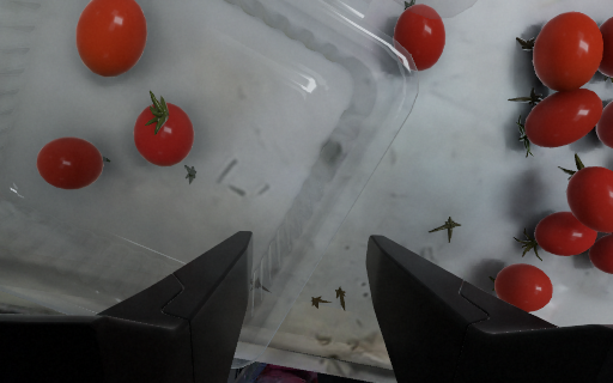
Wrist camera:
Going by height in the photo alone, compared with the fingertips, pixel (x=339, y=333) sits lower.
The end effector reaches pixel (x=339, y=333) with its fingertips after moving 22 mm to the right, 103 mm down and 79 mm forward.
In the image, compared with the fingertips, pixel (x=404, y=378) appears lower.
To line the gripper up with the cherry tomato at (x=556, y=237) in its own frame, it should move 135 mm to the right and 36 mm down.
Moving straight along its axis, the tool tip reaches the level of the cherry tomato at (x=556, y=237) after 71 mm.
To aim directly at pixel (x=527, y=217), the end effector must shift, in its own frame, down.
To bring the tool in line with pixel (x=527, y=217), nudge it right.
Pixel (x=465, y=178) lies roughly 129 mm from the fingertips.
